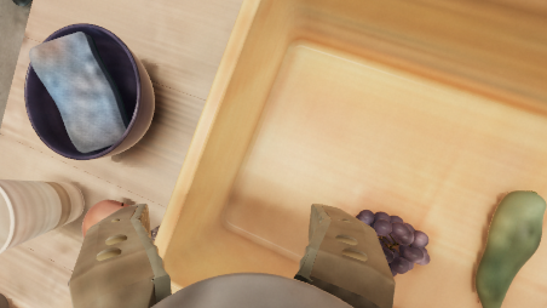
The actual distance between the blue sponge seen at 86,115 and the white round container seen at 35,212 is close to 12.3 centimeters.
The actual distance between the surface at 156,210 and the surface at 255,120 is close to 17.9 centimeters.
The actual distance between the surface at 21,78 and the surface at 260,114 is close to 36.4 centimeters.
The actual distance between the surface at 104,283 and the surface at 390,197 is close to 30.8 centimeters.
